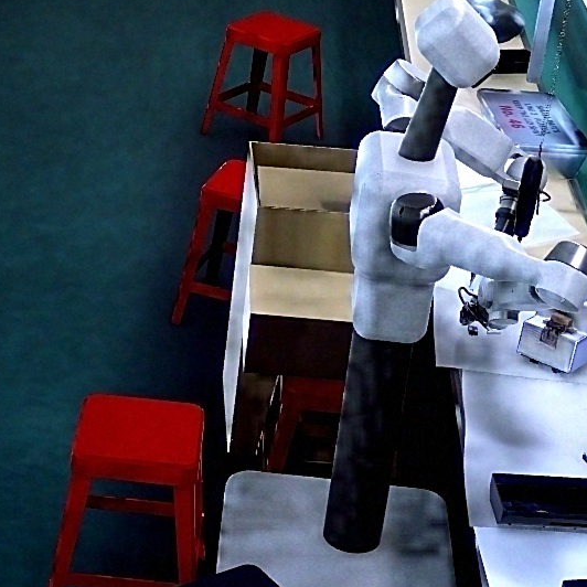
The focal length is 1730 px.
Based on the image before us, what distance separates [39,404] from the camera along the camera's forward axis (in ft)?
15.51

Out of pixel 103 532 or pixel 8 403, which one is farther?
pixel 8 403

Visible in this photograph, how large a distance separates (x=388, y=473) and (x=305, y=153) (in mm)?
1214

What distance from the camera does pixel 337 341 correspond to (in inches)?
162.56

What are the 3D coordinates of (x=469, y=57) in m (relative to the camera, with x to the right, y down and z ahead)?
(0.331, -0.443, 3.253)

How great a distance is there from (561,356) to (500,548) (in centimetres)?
67.6

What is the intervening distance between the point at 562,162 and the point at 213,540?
1351 millimetres

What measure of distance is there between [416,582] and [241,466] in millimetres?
935

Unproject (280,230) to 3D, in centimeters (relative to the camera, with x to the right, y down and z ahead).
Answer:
(-3.2, -15.8, 430.5)

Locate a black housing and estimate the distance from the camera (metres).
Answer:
(564,494), 3.174 metres

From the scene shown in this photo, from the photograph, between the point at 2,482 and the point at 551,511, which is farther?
the point at 2,482

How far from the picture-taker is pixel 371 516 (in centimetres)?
377.4

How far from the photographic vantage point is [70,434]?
15.125 feet

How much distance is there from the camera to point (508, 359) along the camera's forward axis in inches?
144.21

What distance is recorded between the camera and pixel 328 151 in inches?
184.17

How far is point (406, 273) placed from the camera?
3.42 meters

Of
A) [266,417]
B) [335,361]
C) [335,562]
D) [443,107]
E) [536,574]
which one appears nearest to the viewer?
[536,574]

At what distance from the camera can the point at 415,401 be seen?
498.4cm

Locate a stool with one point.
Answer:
[126,435]
